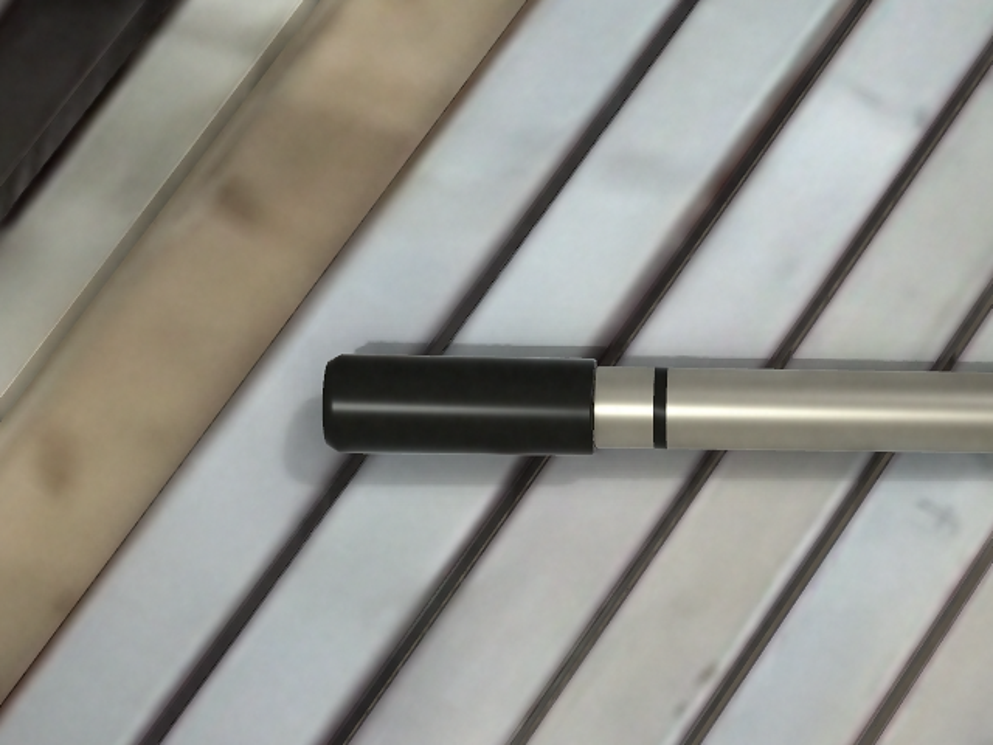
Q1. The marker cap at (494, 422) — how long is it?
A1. 4.1 centimetres

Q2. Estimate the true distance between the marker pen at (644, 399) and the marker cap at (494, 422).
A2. 2.3 centimetres

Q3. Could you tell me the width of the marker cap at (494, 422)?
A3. 1.5 centimetres

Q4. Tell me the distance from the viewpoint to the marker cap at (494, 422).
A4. 48.9 centimetres

